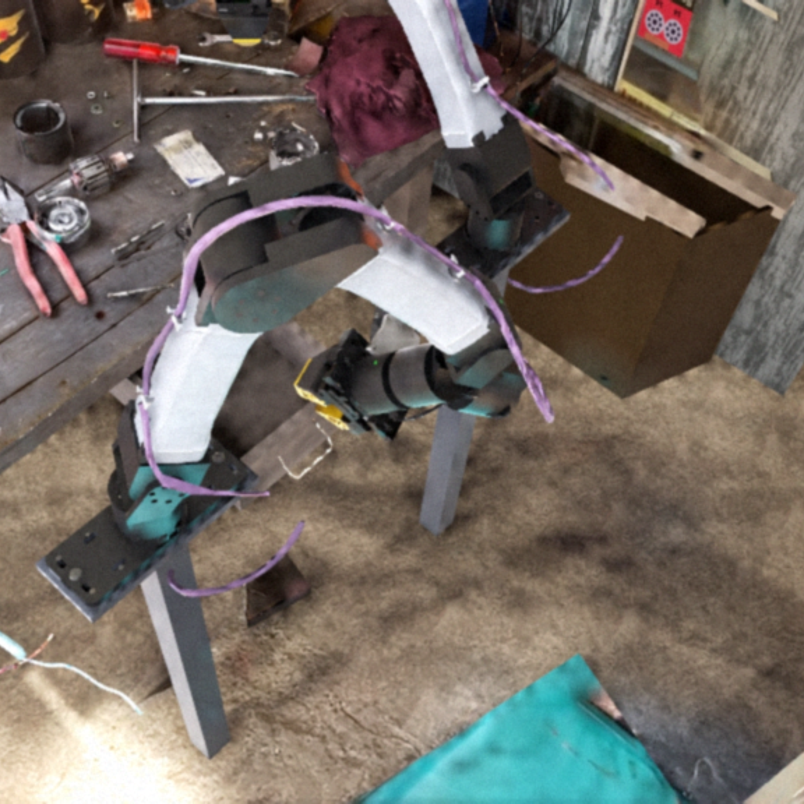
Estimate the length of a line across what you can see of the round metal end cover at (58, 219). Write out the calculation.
Real size ~ 6.0 cm
Opposite edges: (34, 219), (90, 219)
Size in pixels = 90 - 34 = 56 px
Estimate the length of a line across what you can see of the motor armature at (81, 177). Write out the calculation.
Real size ~ 12.2 cm
Opposite edges: (36, 198), (132, 154)
Size in pixels = sqrt((132 - 36)**2 + (198 - 154)**2) = 106 px
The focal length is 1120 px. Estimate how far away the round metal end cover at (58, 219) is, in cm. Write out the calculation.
Depth = focal length * real size / size in pixels = 1120 * 6.0 / 56 = 120.0 cm
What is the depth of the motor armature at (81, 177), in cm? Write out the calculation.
Depth = focal length * real size / size in pixels = 1120 * 12.2 / 106 = 128.9 cm
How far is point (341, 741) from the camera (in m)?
1.74
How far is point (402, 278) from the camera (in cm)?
87.0
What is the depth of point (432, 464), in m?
1.79
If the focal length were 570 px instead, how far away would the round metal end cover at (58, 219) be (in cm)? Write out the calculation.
Depth = focal length * real size / size in pixels = 570 * 6.0 / 56 = 61.1 cm
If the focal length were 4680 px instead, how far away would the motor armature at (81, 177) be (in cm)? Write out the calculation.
Depth = focal length * real size / size in pixels = 4680 * 12.2 / 106 = 538.6 cm
